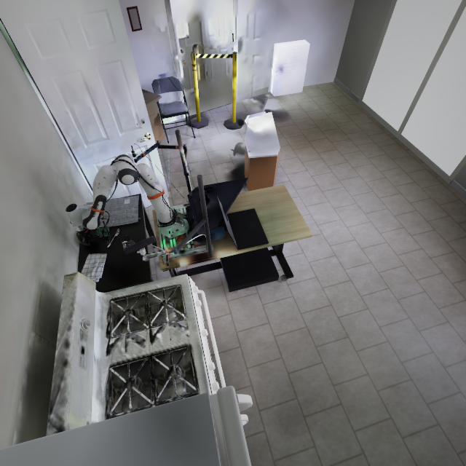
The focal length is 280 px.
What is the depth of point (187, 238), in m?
1.661
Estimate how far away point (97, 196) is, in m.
1.665
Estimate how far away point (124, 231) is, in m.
2.258
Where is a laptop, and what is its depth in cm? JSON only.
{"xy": [241, 231], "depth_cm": 222.6}
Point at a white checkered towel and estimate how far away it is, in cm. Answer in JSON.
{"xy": [97, 262], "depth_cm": 207.0}
